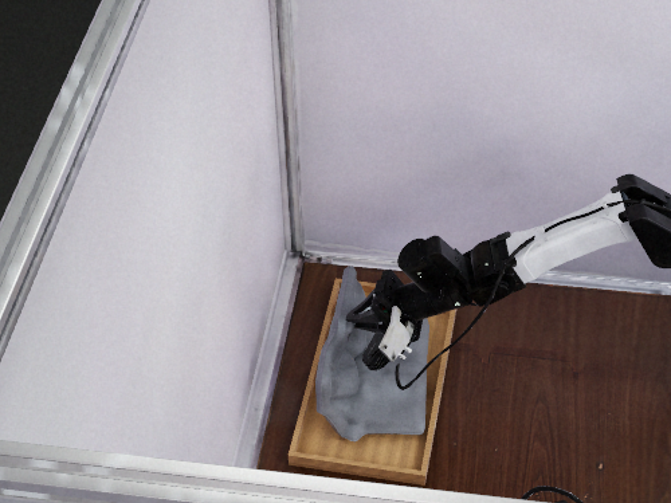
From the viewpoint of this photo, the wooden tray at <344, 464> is 2.07 m away.
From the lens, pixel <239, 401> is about 2.13 m away.
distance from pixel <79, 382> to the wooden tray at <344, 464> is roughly 0.84 m
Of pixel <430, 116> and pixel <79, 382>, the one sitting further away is pixel <430, 116>.
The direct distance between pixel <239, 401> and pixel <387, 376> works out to 0.24 m.
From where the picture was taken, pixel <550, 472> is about 2.08 m away.
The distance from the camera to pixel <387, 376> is 2.18 m.
